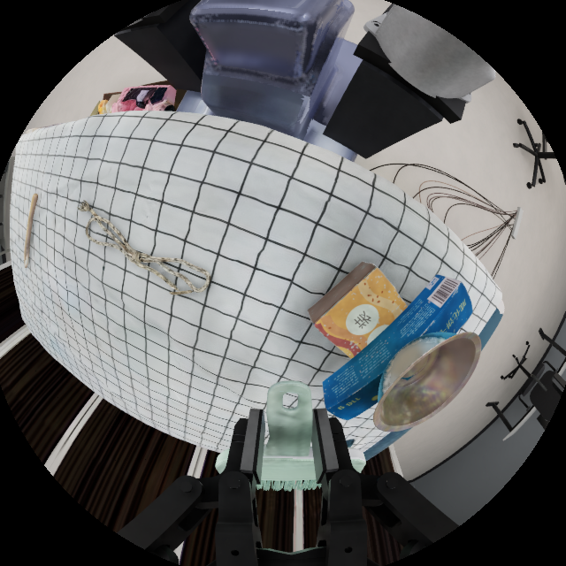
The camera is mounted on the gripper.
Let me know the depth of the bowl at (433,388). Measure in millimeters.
177mm.
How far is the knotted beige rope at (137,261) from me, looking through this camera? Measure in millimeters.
236mm.
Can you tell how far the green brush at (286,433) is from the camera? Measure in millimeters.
88mm.
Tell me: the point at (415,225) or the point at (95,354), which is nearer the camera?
The point at (415,225).
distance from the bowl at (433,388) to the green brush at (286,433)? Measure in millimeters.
203mm.
